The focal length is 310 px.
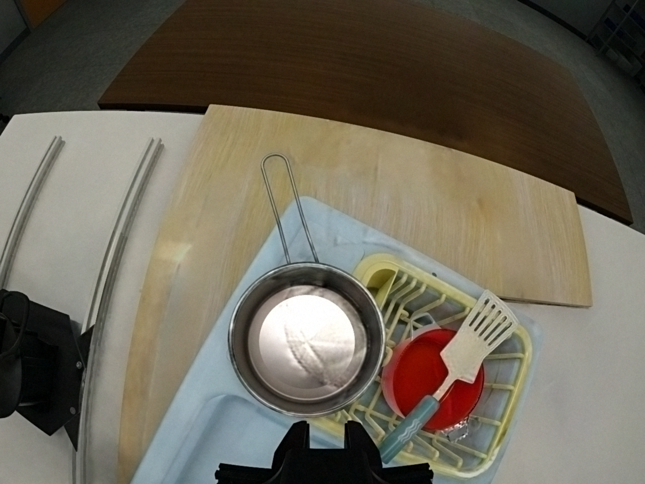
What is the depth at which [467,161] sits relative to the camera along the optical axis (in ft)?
1.336

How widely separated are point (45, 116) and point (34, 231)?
262 mm

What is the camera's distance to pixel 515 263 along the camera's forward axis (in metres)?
0.354

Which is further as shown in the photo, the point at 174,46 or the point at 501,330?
the point at 174,46

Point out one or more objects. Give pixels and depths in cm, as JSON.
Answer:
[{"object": "spatula", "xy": [467, 344], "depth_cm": 21.8}, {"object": "metal pot", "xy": [300, 331], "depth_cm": 21.1}, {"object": "yellow drying rack", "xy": [375, 270], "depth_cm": 23.4}]

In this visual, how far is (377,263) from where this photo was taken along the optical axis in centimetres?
23.6

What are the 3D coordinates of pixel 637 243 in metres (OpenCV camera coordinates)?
(0.699, 0.004, 0.426)

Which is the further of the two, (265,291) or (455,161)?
(455,161)

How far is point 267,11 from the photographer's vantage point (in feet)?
1.851

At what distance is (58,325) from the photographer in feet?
0.824

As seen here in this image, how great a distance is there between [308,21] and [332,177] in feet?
1.476

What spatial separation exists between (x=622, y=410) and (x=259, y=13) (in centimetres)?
108.6

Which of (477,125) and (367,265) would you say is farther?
(477,125)

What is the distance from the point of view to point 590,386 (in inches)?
12.13

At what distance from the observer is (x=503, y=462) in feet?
0.876

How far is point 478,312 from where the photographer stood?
229mm

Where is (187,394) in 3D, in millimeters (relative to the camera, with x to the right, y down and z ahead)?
(-98, 111, 189)

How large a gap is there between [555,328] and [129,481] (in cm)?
56.9
